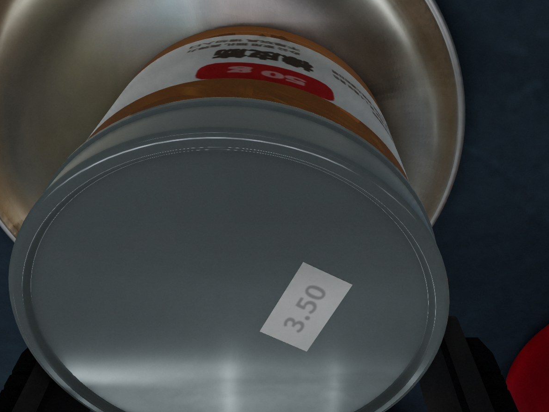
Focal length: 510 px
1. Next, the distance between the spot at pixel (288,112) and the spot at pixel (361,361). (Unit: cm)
5.4 centimeters
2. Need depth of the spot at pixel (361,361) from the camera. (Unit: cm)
10.6 centimeters
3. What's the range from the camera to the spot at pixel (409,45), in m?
0.135 meters
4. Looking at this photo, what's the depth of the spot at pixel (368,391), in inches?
4.4 inches
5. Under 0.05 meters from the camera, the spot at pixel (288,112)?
no
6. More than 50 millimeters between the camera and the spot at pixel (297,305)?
yes
